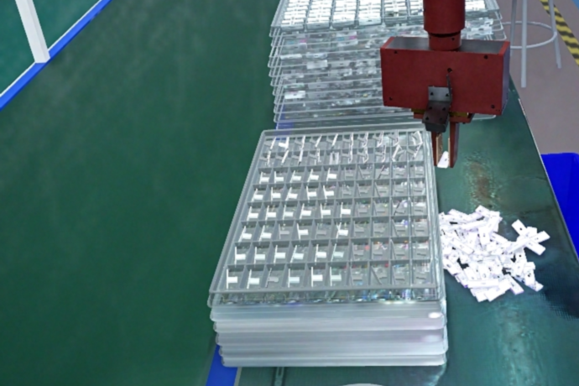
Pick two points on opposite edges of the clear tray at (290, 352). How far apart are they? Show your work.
Real size ≈ 24.9 cm
Opposite edges: (219, 355), (447, 345)
Size in pixels = √((447 - 219)² + (355 - 345)²) = 228 px
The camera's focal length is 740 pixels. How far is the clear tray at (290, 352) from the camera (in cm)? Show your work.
Depth = focal length × real size / size in pixels = 740 × 24.9 / 228 = 80.8 cm
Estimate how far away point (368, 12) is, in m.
1.257
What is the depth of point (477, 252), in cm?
95.5
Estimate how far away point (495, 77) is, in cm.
82.4
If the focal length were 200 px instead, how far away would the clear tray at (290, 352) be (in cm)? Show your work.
Depth = focal length × real size / size in pixels = 200 × 24.9 / 228 = 21.8 cm
